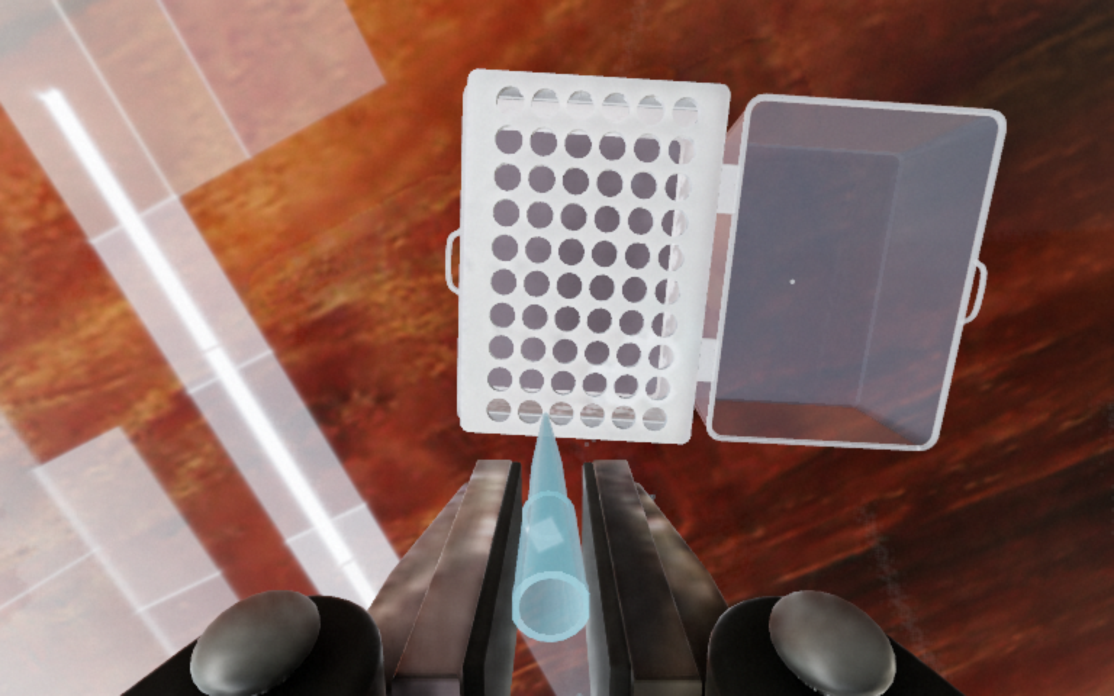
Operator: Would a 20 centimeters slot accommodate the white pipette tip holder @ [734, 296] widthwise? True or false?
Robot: True.
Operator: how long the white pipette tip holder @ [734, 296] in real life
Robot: Around 19.0 centimeters long.
